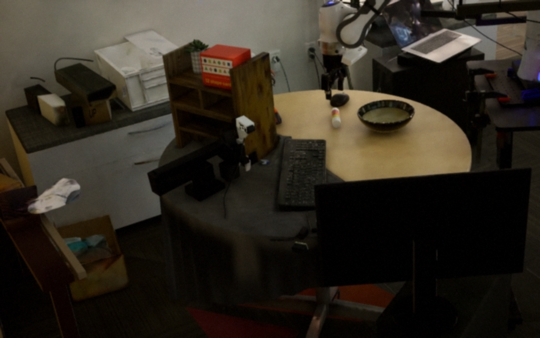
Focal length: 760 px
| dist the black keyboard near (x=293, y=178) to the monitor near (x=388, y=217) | 0.43 meters. |
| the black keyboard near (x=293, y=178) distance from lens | 2.36 meters. |
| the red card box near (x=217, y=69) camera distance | 2.41 meters. |
